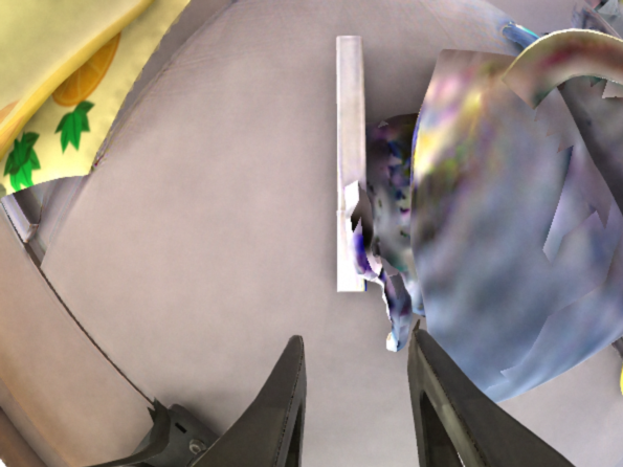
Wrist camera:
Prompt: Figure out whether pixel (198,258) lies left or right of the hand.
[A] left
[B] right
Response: A

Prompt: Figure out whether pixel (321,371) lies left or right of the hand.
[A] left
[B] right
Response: A

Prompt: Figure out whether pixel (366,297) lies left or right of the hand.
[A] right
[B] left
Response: A

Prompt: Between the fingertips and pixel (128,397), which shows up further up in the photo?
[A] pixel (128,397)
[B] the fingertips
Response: B

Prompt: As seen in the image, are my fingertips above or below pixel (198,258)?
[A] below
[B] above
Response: A

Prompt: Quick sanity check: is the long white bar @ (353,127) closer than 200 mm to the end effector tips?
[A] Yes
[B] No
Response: A

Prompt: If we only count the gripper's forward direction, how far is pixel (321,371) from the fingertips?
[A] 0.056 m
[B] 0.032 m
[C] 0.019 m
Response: A

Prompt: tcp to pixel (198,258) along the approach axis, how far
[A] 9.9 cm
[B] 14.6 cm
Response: A

